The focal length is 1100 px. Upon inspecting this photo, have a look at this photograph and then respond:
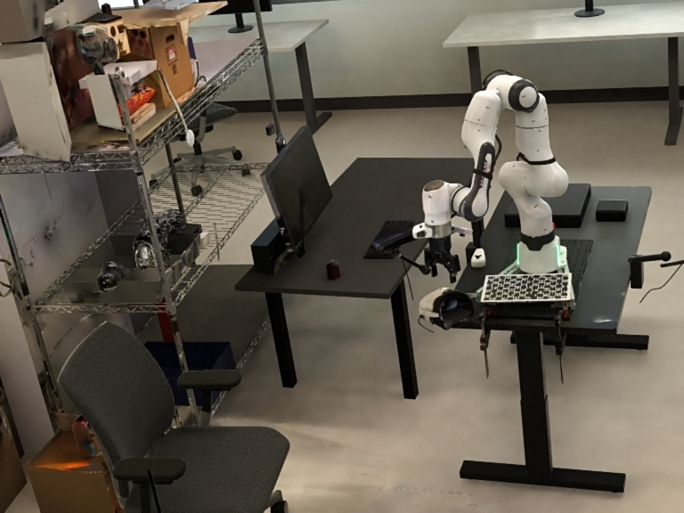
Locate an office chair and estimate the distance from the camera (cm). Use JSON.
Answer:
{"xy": [120, 399], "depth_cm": 364.8}

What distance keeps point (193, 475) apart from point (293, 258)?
128.3 centimetres

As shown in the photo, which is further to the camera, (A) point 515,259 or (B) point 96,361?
(A) point 515,259

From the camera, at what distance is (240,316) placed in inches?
209.11

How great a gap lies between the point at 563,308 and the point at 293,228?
1214 millimetres

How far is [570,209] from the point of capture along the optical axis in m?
4.357

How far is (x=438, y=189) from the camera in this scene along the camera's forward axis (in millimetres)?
3614

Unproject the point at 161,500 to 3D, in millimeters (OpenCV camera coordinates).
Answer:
(-587, 793, 3595)

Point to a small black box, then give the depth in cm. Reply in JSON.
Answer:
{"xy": [618, 209], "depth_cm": 431.8}

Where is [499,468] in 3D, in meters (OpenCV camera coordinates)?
(0.588, 0.791, 4.133)

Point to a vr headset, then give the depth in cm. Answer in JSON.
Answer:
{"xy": [437, 310], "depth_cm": 371.7}

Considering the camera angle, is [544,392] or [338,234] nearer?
[544,392]

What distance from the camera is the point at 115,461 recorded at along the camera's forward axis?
348.7cm

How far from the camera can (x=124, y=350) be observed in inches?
147.75

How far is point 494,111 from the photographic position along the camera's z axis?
3.611m

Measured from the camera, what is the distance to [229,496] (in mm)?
3574

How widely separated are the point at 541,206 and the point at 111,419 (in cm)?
161.7

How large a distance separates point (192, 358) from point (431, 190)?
1.729 meters

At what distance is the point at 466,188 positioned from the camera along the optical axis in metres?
3.657
